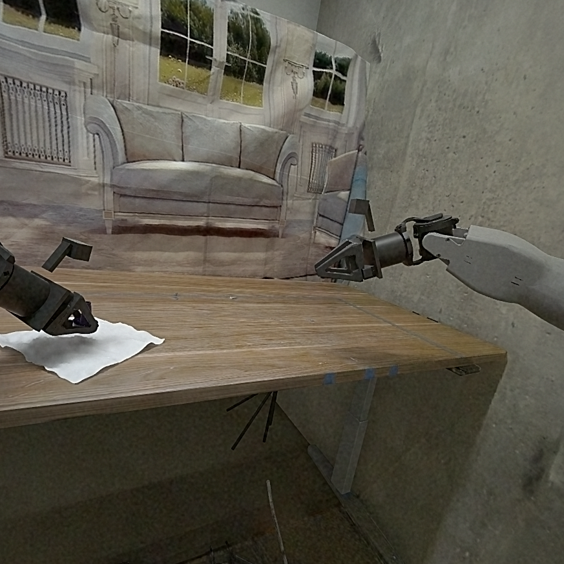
Comparing pixel (x=344, y=290) with the white tissue paper @ (x=72, y=353), the object at greater depth is pixel (x=344, y=290).
Pixel (x=359, y=539) is at a depth of 122.2 centimeters.
The estimated depth of pixel (x=415, y=158) from the camera is 124.3 centimeters.
Measured from the camera, pixel (x=150, y=318) is 70.7 centimeters away.
In this image, the depth of pixel (x=482, y=336) is roughly 98.3 centimeters.
